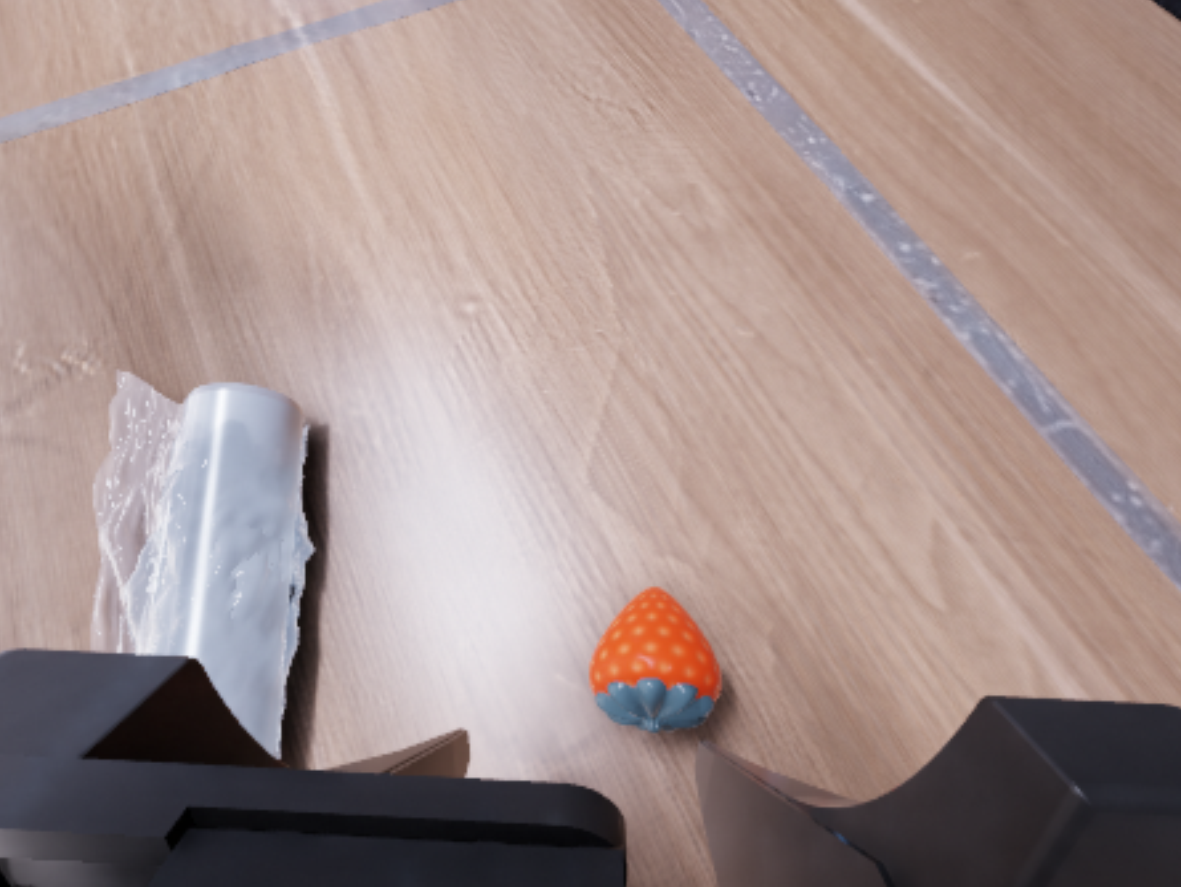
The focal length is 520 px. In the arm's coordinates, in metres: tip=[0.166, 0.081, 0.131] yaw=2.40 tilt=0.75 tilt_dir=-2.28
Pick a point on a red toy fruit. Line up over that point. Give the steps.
Red toy fruit: pixel (664, 649)
Spot straight below the gripper: (586, 722)
Error right in the image ≈ 0.025 m
Error up in the image ≈ 0.029 m
Image right, in the arm's axes = (cos(yaw), sin(yaw)) = (cos(2.40), sin(2.40)) = (-0.737, 0.675)
Image up, in the arm's axes = (-sin(yaw), cos(yaw)) = (-0.675, -0.737)
Move = error right · image right + error up · image up = 0.025 · (-0.737, 0.675) + 0.029 · (-0.675, -0.737) = (-0.038, -0.004) m
Goal = tip + move = (0.166, 0.081) + (-0.038, -0.004) = (0.128, 0.077) m
Distance to move = √((-0.038)² + (-0.004)²) = 0.038 m
Lined up before moving (within 0.02 m)? 0.038 ≥ 0.02, so no
